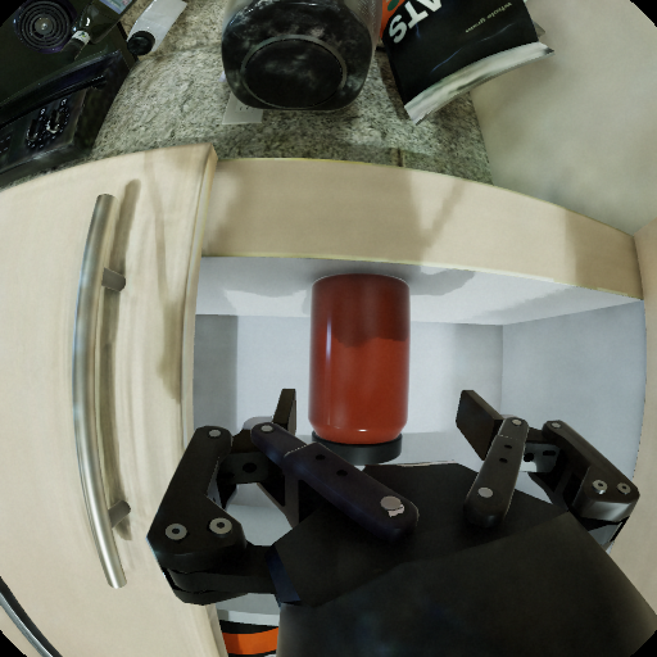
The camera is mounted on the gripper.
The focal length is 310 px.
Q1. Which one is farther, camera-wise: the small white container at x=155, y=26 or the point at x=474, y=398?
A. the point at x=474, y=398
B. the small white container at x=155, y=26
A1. B

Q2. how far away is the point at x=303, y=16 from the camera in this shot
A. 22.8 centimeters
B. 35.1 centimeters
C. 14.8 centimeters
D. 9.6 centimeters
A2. A

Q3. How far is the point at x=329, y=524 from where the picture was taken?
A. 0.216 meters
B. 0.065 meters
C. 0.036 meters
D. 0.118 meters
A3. B

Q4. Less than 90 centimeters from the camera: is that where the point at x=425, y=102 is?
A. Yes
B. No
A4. A

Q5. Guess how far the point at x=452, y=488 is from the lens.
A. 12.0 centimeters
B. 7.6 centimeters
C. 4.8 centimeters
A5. B

